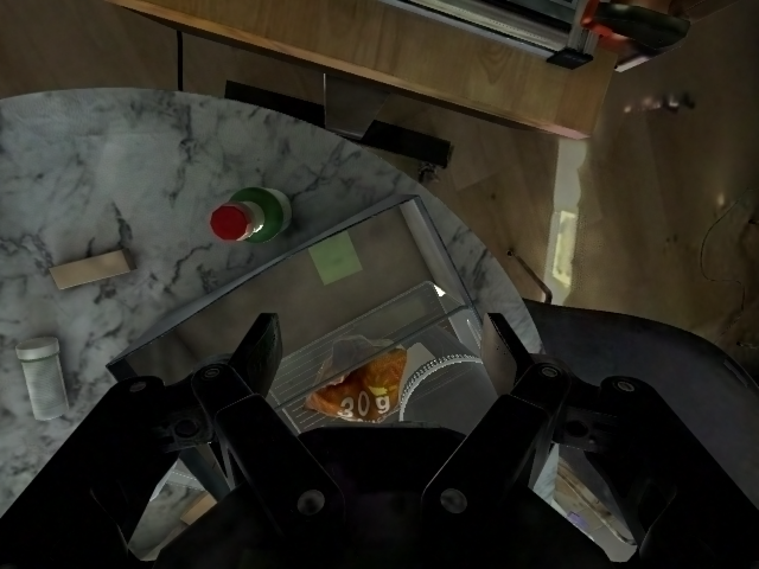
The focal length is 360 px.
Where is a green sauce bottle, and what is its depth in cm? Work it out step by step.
Pixel: (267, 215)
Edge pixels: (245, 187), (273, 238)
Span in pixels = sqrt((273 - 245)**2 + (238 - 187)**2) = 58 px
Real span ~ 4.8 cm
Depth = focal length * real span / span in pixels = 360 * 4.8 / 58 = 29.8 cm
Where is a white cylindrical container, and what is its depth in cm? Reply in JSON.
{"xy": [52, 381], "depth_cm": 39.5}
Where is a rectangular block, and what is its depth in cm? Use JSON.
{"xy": [62, 279], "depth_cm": 38.0}
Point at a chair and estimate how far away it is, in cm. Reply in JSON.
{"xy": [622, 538], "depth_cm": 111.8}
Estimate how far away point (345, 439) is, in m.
0.09
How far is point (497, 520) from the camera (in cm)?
6.9
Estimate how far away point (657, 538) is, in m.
0.06
